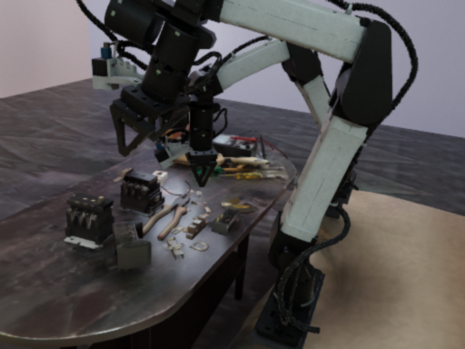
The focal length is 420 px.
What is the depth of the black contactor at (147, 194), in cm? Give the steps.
Real size ≈ 10.7 cm
Opposite edges: (120, 187), (165, 200)
Size in pixels = √((165 - 120)² + (200 - 187)²) = 47 px
Depth = focal length · real size / size in pixels = 420 · 10.7 / 47 = 95.6 cm
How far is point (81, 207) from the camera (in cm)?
83.0
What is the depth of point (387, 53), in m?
0.505
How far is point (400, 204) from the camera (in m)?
1.333
